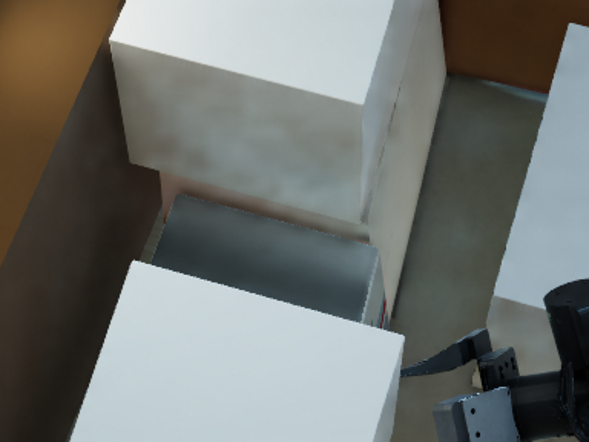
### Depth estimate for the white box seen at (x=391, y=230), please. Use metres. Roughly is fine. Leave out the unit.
1.9

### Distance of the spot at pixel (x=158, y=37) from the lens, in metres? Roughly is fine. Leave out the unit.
1.6

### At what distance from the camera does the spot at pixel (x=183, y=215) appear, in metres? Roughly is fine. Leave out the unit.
1.8

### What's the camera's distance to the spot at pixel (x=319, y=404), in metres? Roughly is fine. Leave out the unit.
1.4

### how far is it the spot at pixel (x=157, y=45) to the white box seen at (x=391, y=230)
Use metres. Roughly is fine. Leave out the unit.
0.4

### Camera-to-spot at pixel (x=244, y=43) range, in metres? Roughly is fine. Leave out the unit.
1.6

